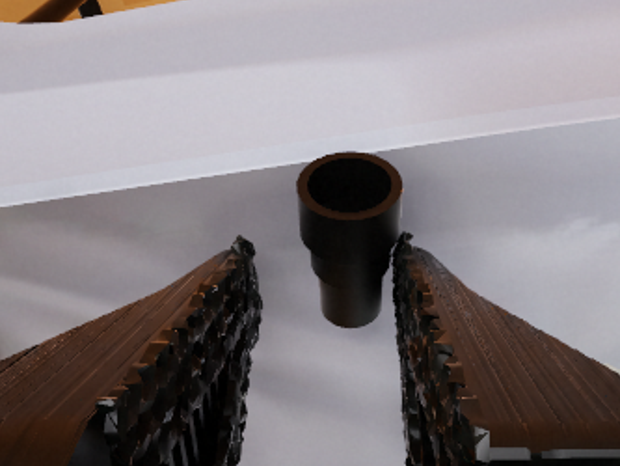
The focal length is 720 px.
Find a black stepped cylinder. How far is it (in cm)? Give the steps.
Position in the image: (328, 189)
Edges: (349, 150), (349, 328)
Apparent size = 328 - 150 = 178 px
Physical size ~ 3.4 cm
Distance from the camera = focal length * physical size / apparent size = 720 * 3.4 / 178 = 13.8 cm
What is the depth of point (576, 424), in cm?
6.3
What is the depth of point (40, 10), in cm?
57.5
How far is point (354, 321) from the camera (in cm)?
13.7
